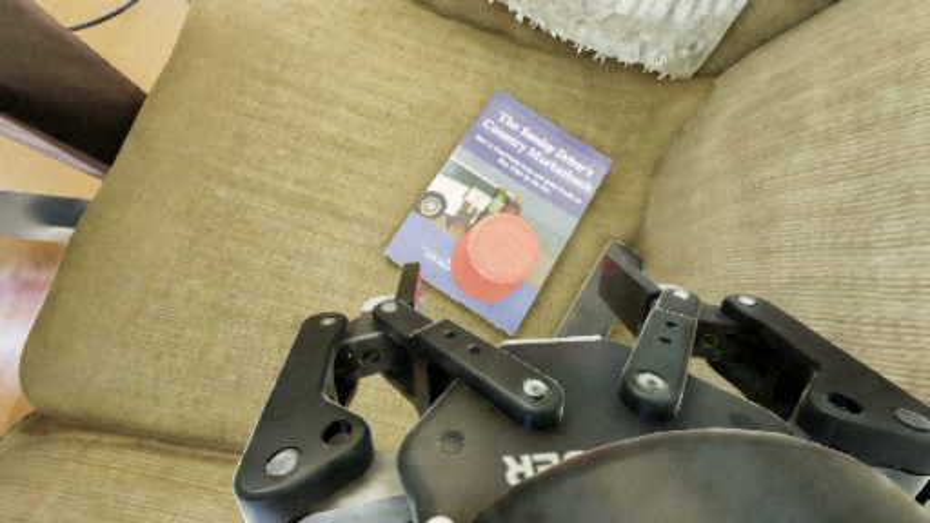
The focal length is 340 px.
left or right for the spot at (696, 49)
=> right
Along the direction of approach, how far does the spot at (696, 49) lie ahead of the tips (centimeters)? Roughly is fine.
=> 28 cm
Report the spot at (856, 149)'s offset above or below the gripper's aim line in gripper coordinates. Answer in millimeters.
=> 51 mm up
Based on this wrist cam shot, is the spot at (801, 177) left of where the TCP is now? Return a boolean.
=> false
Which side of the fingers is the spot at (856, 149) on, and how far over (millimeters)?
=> 222 mm right
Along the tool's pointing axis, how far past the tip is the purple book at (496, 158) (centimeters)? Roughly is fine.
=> 22 cm
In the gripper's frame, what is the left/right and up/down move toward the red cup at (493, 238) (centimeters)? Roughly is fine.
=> 1 cm right, 2 cm down
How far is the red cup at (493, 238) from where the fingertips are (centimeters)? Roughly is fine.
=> 10 cm
